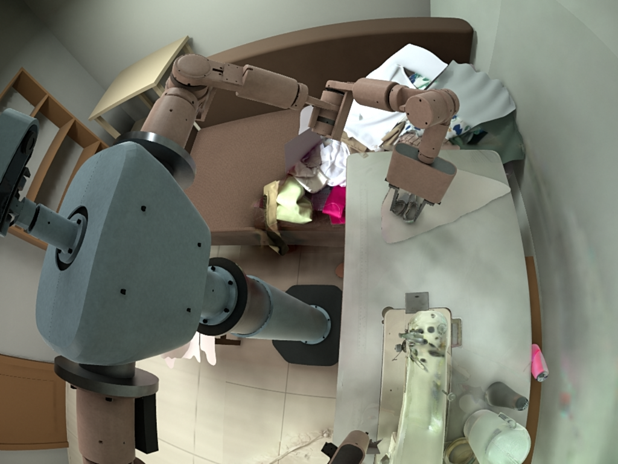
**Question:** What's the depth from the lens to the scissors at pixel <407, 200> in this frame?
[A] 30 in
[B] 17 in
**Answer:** A

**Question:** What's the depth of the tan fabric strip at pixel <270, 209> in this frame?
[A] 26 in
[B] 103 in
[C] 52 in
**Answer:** C

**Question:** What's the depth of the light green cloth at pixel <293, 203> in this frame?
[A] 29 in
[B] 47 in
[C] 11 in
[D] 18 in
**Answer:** B

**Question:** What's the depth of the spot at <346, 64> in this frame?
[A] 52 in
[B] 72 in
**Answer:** A

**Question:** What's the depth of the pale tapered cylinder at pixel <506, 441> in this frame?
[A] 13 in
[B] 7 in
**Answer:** A

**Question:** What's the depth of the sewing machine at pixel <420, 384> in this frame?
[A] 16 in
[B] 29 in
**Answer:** A

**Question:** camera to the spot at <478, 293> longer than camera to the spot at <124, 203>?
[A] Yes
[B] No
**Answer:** A

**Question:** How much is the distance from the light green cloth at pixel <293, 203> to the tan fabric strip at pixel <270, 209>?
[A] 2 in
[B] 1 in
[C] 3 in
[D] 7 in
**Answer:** D

